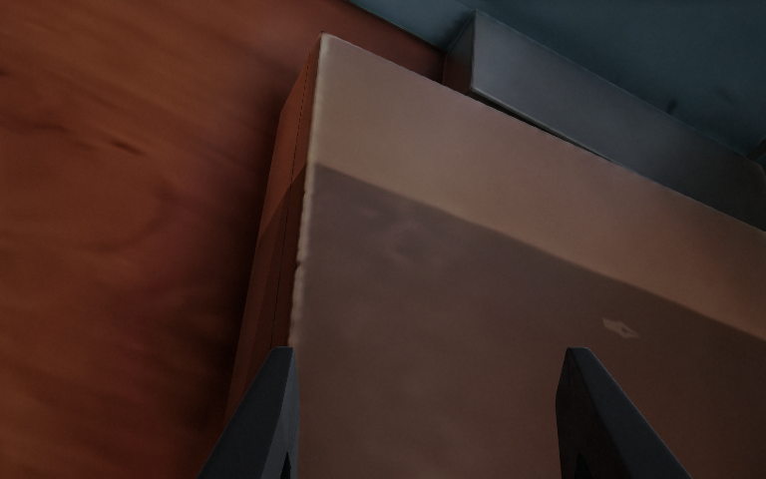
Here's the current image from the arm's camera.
**Question:** What is the fingertip distance to pixel (120, 119)? Give it in centimeters. Answer in a sentence.
**Answer:** The gap is 20.7 cm.

**Question:** Say how far the tool tip is from the flat brown box at pixel (254, 330). Give it in centimeters. Tell me briefly.
**Answer:** Close to 11.8 cm.

**Question:** I need the distance from the fingertips to the dark gray box at pixel (456, 46). Give it in centimeters. Tell me briefly.
**Answer:** 32.7 cm from the fingertips.

**Question:** What lateral offset do the fingertips have to make up to be aligned with pixel (544, 452)? Give it in centimeters. Tell me briefly.
**Answer:** 3.6 cm right or so.

**Question:** Hey, is pixel (181, 429) within 19 cm of your fingertips right now?
**Answer:** yes

**Question:** how far away is pixel (544, 452) from the camera in this shot
Give it in centimeters. Tell me briefly.
**Answer:** About 22.5 cm from the camera.

